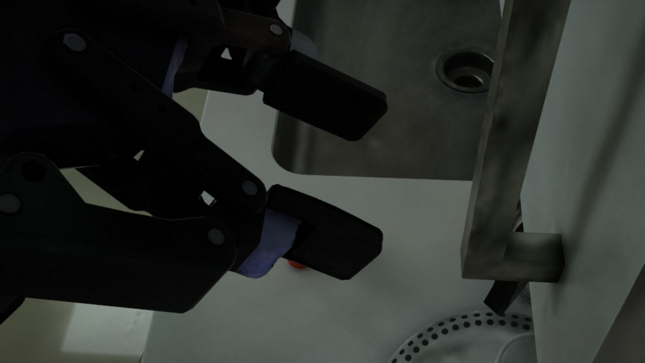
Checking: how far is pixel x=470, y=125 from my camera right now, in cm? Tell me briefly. It's 118.2cm away.
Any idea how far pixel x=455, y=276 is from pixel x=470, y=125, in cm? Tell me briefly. roughly 39.3cm
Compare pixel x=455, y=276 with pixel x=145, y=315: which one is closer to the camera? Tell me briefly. Pixel x=455, y=276, I think.
